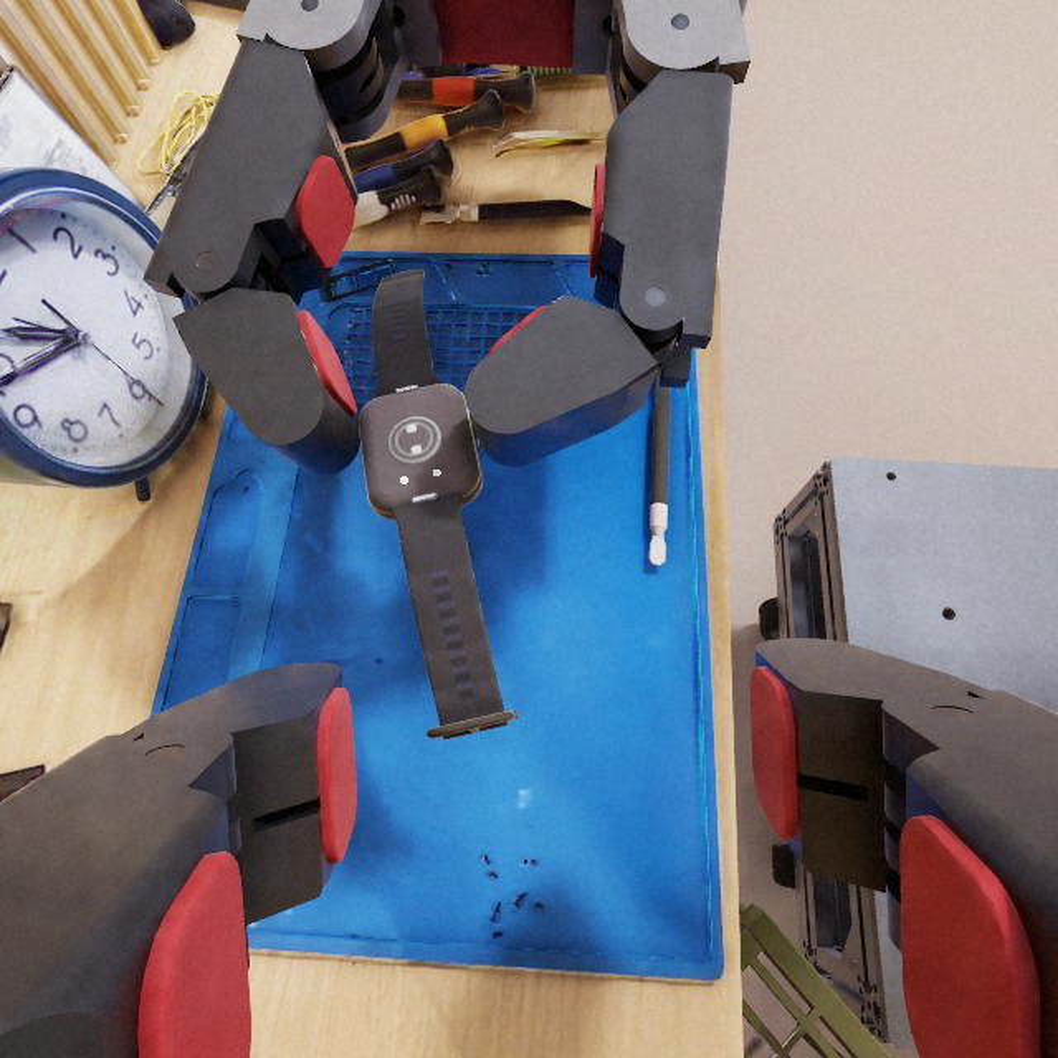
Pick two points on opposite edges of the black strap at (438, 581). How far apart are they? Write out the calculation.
True size ≈ 7.5 cm
Edge pixels: (419, 496), (473, 732)
Size in pixels = √((473 − 419)² + (732 − 496)²) = 242 px
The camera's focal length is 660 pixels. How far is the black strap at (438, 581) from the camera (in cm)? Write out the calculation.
Depth = focal length × true size / size in pixels = 660 × 7.5 / 242 = 20.5 cm
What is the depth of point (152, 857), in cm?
7.7
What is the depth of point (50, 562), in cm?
29.3
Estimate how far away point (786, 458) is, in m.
1.134
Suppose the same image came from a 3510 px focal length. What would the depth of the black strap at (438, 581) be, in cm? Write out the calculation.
Depth = focal length × true size / size in pixels = 3510 × 7.5 / 242 = 108.8 cm
